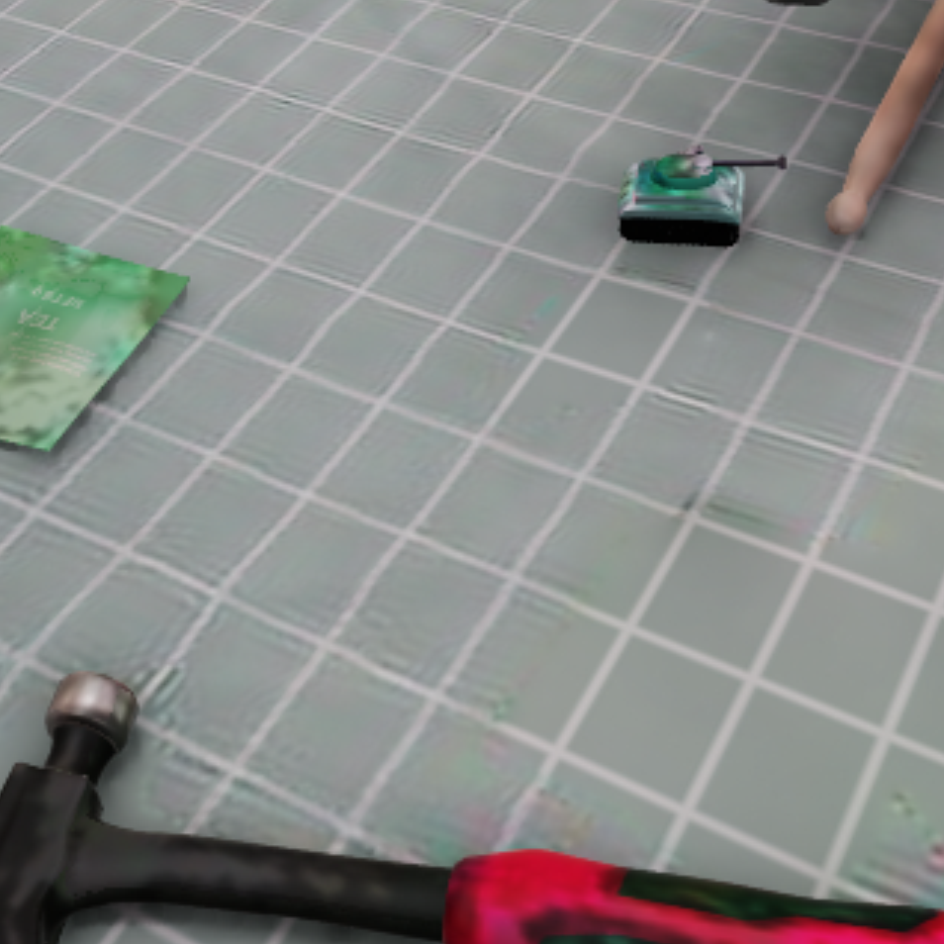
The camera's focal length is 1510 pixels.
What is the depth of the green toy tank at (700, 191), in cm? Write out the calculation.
Real size ≈ 3.4 cm
Edge pixels: (697, 246), (703, 154)
Size in the image = √((703 − 697)² + (246 − 154)²) = 92 px
Depth = focal length × real size / size in the image = 1510 × 3.4 / 92 = 55.8 cm
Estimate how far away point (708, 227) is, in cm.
55.7
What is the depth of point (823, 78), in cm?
63.9
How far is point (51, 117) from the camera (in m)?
0.666
